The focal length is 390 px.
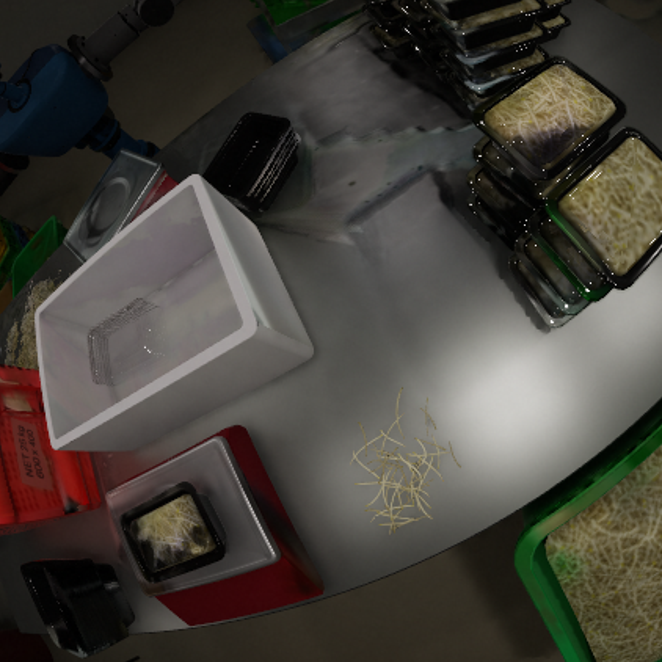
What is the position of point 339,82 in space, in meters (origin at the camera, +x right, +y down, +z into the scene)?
(0.029, -0.562, 0.761)

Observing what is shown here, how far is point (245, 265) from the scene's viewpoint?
0.54 meters

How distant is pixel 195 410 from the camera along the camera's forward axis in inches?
25.22

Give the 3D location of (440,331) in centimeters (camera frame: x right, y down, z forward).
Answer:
(17.0, 0.3, 59.5)

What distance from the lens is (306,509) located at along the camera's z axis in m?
0.60

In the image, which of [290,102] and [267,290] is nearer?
[267,290]

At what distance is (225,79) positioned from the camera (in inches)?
79.85

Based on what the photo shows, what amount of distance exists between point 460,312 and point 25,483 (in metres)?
0.85

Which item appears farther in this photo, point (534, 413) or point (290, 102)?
point (290, 102)

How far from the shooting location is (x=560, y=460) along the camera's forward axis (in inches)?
19.52

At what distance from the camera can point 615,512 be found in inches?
15.09

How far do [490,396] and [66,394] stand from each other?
2.457ft

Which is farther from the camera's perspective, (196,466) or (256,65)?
(256,65)

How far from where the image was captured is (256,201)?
2.188ft

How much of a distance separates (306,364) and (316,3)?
1845 millimetres

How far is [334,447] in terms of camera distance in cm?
61.0

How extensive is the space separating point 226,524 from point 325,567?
18.1 cm
